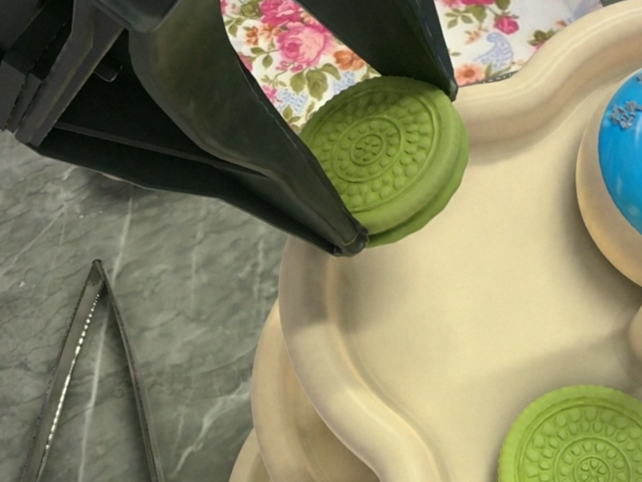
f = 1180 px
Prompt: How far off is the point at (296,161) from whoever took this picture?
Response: Roughly 24.6 cm

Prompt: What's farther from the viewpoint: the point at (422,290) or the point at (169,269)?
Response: The point at (169,269)

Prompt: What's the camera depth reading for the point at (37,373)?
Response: Roughly 59.2 cm

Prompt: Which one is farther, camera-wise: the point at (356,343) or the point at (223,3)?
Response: The point at (223,3)

